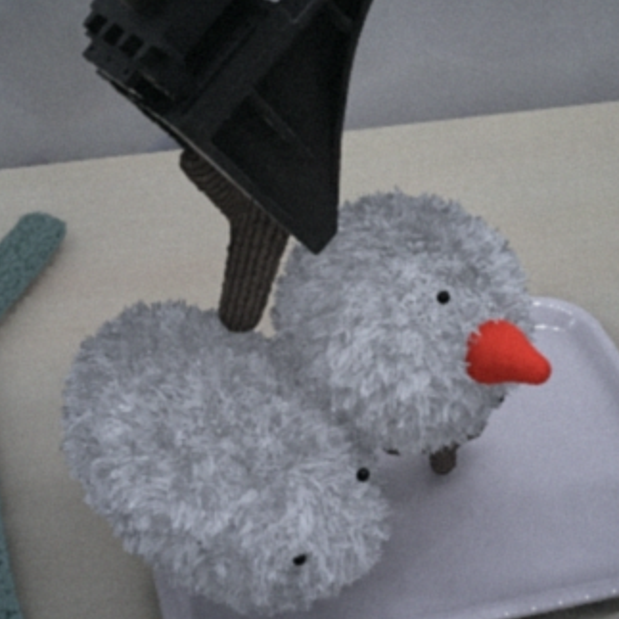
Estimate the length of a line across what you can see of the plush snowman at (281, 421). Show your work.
True span ≈ 17.6 cm
Opposite edges: (189, 594), (404, 192)
Span in the image = √((404 - 189)² + (594 - 192)²) = 456 px
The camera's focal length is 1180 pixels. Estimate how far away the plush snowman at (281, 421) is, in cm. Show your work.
Distance = focal length × true span / span in the image = 1180 × 17.6 / 456 = 45.5 cm
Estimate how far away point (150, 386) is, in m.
0.421
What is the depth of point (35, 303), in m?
0.675
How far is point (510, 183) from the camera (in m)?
0.773
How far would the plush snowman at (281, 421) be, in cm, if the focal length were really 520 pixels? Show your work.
Distance = focal length × true span / span in the image = 520 × 17.6 / 456 = 20.1 cm
